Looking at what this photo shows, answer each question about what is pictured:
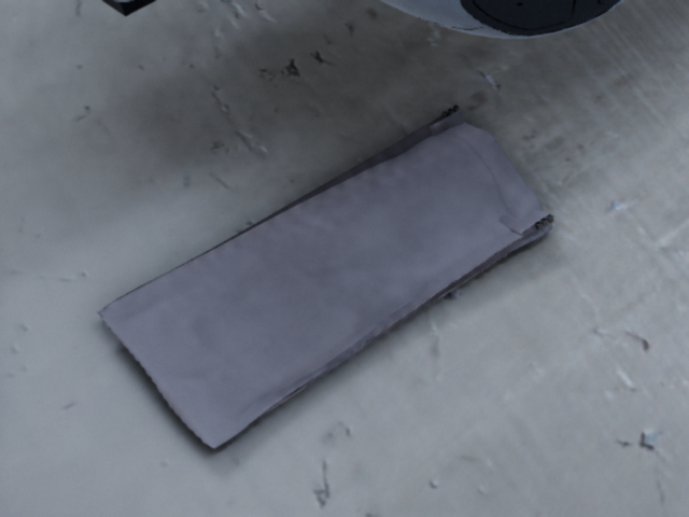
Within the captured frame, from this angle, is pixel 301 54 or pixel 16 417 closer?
pixel 16 417

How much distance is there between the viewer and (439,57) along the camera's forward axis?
105.4cm

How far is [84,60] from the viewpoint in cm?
105.8

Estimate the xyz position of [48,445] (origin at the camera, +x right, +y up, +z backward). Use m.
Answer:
(-0.122, -0.077, -0.949)

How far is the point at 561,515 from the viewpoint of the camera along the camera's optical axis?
0.926 meters

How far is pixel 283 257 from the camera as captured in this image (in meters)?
0.975

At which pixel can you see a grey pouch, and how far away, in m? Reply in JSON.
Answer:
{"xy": [222, 325], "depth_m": 0.961}

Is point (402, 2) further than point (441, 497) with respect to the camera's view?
No

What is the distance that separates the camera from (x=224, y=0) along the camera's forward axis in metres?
1.075

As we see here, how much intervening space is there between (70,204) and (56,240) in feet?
0.065

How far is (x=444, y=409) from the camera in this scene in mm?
953

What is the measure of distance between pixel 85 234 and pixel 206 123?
78 mm

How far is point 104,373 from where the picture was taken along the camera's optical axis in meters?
0.967

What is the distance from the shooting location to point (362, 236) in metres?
0.979

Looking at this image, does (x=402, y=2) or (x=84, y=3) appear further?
(x=84, y=3)

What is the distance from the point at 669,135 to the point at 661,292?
83 mm

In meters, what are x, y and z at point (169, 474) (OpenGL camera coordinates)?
(-0.071, -0.088, -0.940)

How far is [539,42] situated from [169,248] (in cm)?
19.9
